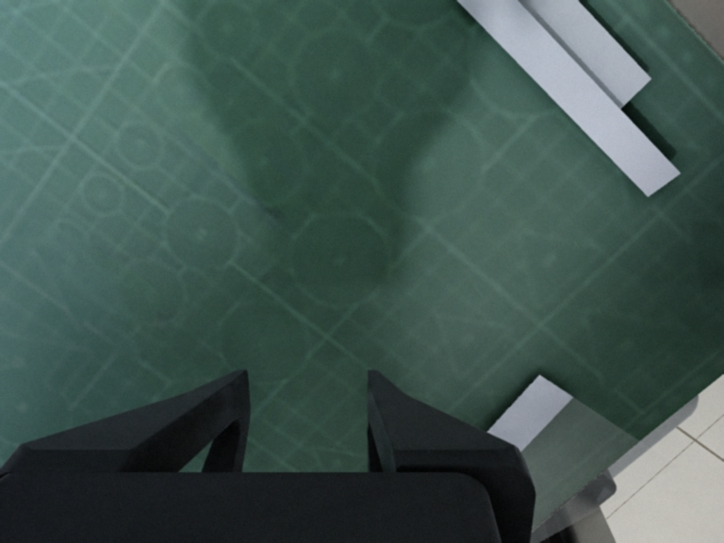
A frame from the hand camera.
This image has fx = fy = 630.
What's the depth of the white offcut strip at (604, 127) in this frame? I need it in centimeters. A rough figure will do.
The depth is 18 centimeters.
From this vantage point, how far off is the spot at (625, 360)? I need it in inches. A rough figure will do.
It's 8 inches away.
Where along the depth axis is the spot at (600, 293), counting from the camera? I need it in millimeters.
Close to 202 millimeters.
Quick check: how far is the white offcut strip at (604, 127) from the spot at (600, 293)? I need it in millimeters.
Estimated: 54 millimeters.
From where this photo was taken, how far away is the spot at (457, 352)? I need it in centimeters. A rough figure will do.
It's 21 centimeters away.
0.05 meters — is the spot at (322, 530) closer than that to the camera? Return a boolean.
False
